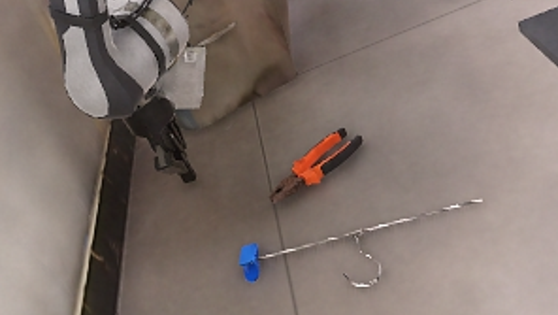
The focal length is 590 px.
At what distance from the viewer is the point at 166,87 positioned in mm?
807

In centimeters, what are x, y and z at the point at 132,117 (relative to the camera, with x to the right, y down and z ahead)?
(-21.1, -5.7, 81.6)

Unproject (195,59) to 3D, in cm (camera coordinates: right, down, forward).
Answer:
(-12.6, -14.4, 84.3)

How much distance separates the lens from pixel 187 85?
793 millimetres

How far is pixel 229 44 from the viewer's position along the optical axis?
0.989 metres

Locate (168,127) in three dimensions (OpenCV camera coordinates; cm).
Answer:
(-17.2, -4.7, 88.4)

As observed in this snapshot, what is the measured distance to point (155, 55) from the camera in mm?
675

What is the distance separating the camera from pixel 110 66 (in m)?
0.621

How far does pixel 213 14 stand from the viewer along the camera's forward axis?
3.122ft

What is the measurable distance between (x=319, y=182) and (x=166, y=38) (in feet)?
0.979

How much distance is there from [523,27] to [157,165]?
498 millimetres

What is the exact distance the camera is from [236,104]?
1.055m

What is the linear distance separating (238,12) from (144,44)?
332mm

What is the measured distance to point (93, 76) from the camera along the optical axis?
0.624 meters

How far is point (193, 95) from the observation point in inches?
30.52
